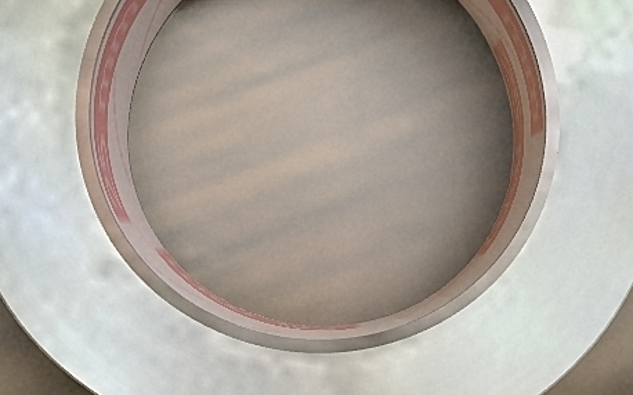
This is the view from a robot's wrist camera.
At what distance from the camera does the surface at x=536, y=37 appear?
15.3 centimeters
The surface at x=463, y=253 vs the surface at x=495, y=354, which is nearer the lens?
the surface at x=495, y=354
What's the distance between the surface at x=463, y=253 and the surface at x=217, y=365?
3.9 centimeters
Estimate the camera's range to the surface at x=35, y=297.
15.2 centimeters
Estimate depth: the surface at x=530, y=303.
15.1 centimeters
Distance from the surface at x=35, y=297 to the surface at x=536, y=37?
5.2 centimeters
How far do you reckon the surface at x=495, y=354 is from the surface at x=530, y=303?
0.6 centimeters
Let me know whether the surface at x=36, y=289 is farther from the camera than 6 centimeters.
yes
